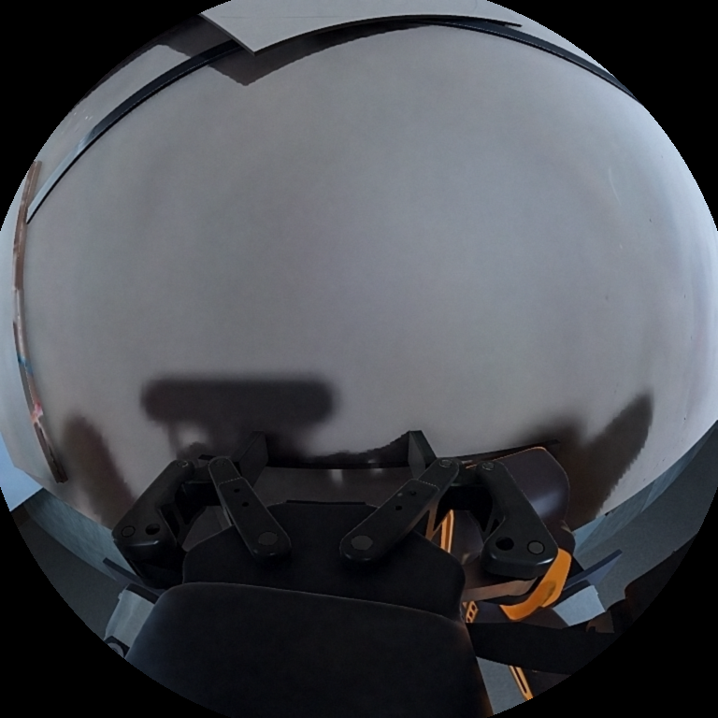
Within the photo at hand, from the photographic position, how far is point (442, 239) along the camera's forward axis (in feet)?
0.420

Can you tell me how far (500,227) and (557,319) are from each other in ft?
0.230

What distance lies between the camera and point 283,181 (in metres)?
0.120

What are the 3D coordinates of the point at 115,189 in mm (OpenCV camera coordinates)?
(-194, -135, 112)

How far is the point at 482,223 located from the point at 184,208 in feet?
0.596

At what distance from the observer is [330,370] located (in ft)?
0.458

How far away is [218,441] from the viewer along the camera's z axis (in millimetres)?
147

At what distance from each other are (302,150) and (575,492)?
1.129 feet

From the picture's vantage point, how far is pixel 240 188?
120mm

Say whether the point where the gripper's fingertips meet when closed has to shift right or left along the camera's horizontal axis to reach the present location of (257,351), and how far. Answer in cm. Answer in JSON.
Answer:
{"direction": "left", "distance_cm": 4.2}

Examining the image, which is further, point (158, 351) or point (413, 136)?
point (158, 351)

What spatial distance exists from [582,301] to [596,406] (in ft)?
0.288

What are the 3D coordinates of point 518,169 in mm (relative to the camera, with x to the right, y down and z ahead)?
(105, -124, 118)

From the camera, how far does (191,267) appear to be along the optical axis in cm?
12.8

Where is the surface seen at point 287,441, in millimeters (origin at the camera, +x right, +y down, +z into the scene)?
(-42, 49, 147)

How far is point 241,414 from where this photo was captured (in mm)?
144

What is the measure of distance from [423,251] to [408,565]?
0.137 metres

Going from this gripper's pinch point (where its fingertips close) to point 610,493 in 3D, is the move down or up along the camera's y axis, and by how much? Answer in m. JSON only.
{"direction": "down", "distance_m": 0.102}

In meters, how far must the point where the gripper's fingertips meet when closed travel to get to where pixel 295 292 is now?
0.091

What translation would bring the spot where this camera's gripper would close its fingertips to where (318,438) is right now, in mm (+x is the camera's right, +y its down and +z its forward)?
(-10, -3, -14)

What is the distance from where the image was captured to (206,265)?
0.419 feet

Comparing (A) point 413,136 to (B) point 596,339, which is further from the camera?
(B) point 596,339

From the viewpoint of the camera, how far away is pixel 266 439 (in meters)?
0.147

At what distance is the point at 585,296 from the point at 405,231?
13.8cm
